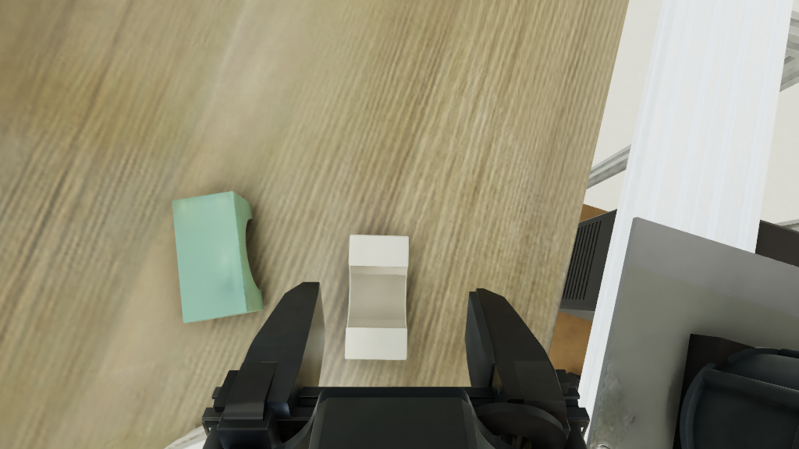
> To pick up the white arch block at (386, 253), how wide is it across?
Around 1 in
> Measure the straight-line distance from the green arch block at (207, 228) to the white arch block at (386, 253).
Around 4 in
